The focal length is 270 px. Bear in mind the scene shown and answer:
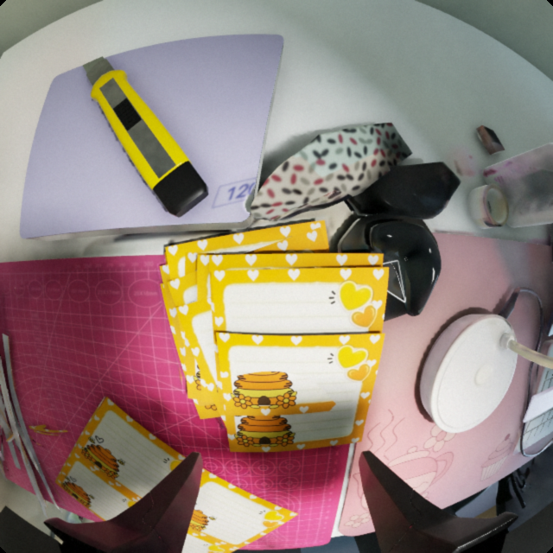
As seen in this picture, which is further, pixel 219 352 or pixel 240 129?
pixel 219 352

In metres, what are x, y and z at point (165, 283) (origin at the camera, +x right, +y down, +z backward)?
(-0.068, 0.004, -0.153)

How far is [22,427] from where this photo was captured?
152 mm

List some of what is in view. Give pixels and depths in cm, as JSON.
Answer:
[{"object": "yellow craft knife", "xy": [117, 97], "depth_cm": 11.1}, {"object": "yellow note", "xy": [350, 388], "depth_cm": 15.3}, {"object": "white desk lamp", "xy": [447, 385], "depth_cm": 14.6}, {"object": "patterned pouch", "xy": [359, 155], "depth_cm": 13.6}]

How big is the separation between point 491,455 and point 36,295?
47.9 cm

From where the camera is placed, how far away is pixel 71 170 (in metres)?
0.124

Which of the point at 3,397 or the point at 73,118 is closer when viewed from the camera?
the point at 73,118

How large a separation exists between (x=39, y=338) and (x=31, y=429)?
0.388 feet

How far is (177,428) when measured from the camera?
163 millimetres

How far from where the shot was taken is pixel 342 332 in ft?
0.479

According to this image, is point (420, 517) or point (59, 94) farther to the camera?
point (59, 94)

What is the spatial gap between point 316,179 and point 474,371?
0.563 ft

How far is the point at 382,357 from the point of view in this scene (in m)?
0.167

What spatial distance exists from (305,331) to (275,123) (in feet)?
0.446

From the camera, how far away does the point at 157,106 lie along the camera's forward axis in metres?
0.125

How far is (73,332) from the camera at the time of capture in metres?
0.155

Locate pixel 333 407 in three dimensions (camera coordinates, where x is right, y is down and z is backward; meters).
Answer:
(0.038, 0.086, -0.157)

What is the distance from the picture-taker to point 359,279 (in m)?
0.137
